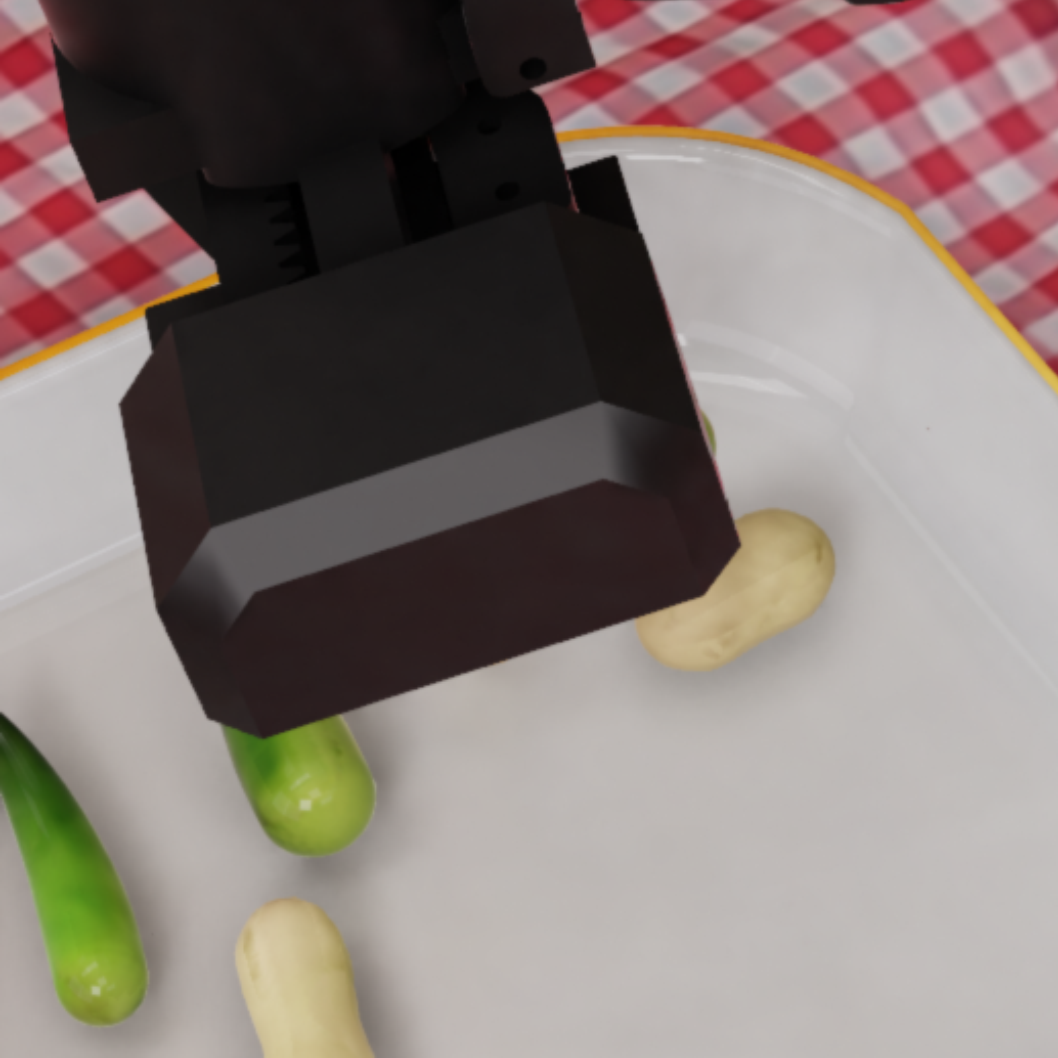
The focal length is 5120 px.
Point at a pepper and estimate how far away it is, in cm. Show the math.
Position in the image: (82, 934)
Opposite edges: (27, 877), (108, 855)
Apparent span = sqrt((108 - 27)^2 + (877 - 855)^2) = 84 px
Actual span ≈ 1.1 cm
Distance = focal length * actual span / apparent span = 5120 * 1.1 / 84 = 67.0 cm
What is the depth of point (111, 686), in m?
0.712
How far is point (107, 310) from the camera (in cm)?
76.5
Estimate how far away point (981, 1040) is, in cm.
66.9
